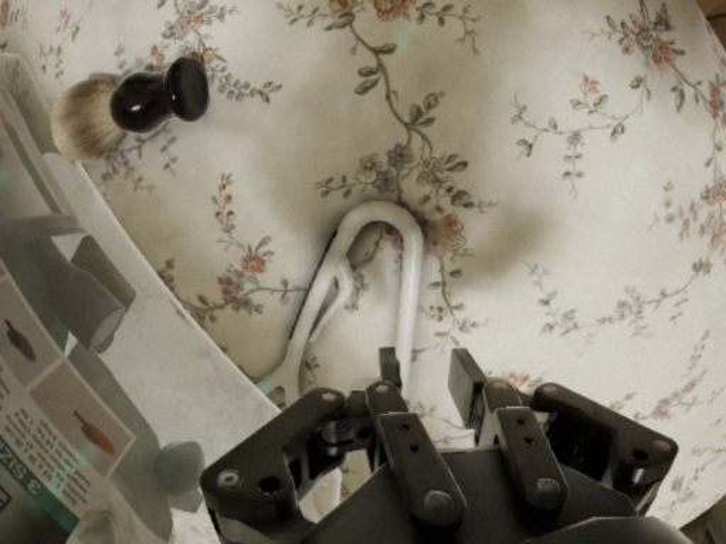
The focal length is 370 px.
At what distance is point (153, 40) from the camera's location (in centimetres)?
15.9

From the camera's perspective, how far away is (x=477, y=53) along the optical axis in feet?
0.45

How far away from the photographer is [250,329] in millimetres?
227

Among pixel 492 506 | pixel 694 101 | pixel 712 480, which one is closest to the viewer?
pixel 492 506

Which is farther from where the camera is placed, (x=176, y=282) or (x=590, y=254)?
(x=176, y=282)

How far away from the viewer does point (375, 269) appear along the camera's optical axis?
0.20 m

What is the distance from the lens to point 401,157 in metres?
0.17

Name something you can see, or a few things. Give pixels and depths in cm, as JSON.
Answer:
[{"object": "shaving brush", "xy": [109, 112], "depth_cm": 15.4}, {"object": "clothing hanger", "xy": [399, 218], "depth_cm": 18.2}]

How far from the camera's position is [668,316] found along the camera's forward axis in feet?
0.59

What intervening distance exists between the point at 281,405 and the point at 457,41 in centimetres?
26.7

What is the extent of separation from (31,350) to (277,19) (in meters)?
0.20

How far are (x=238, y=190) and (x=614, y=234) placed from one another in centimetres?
20.4

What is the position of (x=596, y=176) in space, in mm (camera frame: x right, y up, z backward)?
(117, 48, -154)

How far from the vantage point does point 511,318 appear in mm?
197

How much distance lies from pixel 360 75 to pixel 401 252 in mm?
96

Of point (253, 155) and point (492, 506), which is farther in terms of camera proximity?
point (253, 155)

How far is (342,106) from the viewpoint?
0.16 m

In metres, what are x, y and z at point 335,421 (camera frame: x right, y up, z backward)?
(-0.009, -0.048, -0.110)
